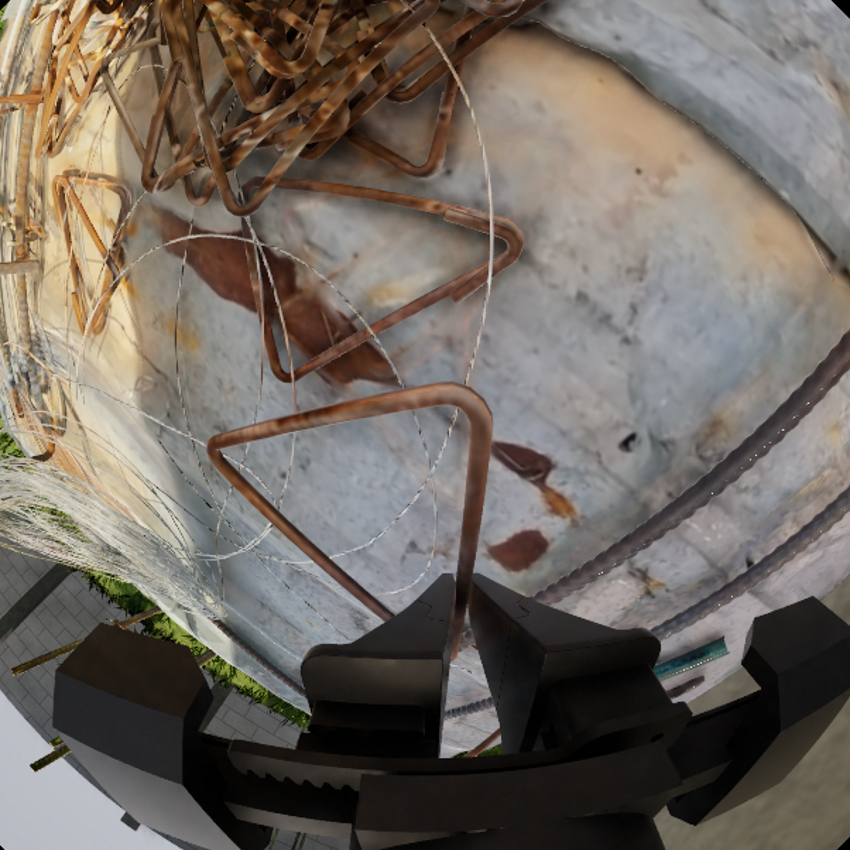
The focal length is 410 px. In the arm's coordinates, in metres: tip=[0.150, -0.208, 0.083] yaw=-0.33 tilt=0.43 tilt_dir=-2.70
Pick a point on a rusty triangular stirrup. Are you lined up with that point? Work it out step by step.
Rusty triangular stirrup: at (312, 86)
Going straight down, the gripper lands at: (497, 464)
Error right in the image ≈ -0.073 m
Error up in the image ≈ 0.176 m
Image right, in the arm's axes = (cos(yaw), sin(yaw)) = (cos(-0.33), sin(-0.33)) = (0.946, -0.324)
Image up, in the arm's axes = (-sin(yaw), cos(yaw)) = (0.324, 0.946)
Move = error right * image right + error up * image up = -0.073 * (0.946, -0.324) + 0.176 * (0.324, 0.946) = (-0.012, 0.190) m
Goal = tip + move = (0.150, -0.208) + (-0.012, 0.190) = (0.138, -0.018) m
Length of the move = sqrt((-0.012)^2 + 0.190^2) = 0.190 m
Lined up (within 0.02 m)? 0.190 >= 0.02, so no
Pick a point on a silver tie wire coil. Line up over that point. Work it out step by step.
Silver tie wire coil: at (141, 540)
Going straight down, the gripper lands at: (497, 464)
Error right in the image ≈ -0.252 m
Error up in the image ≈ -0.087 m
Image right, in the arm's axes = (cos(yaw), sin(yaw)) = (cos(-0.33), sin(-0.33)) = (0.946, -0.324)
Image up, in the arm's axes = (-sin(yaw), cos(yaw)) = (0.324, 0.946)
Move = error right * image right + error up * image up = -0.252 * (0.946, -0.324) + (-0.087) * (0.324, 0.946) = (-0.267, -0.001) m
Goal = tip + move = (0.150, -0.208) + (-0.267, -0.001) = (-0.117, -0.209) m
Length of the move = sqrt((-0.267)^2 + (-0.001)^2) = 0.267 m
Lined up to begin with (within 0.02 m)? 0.267 >= 0.02, so no
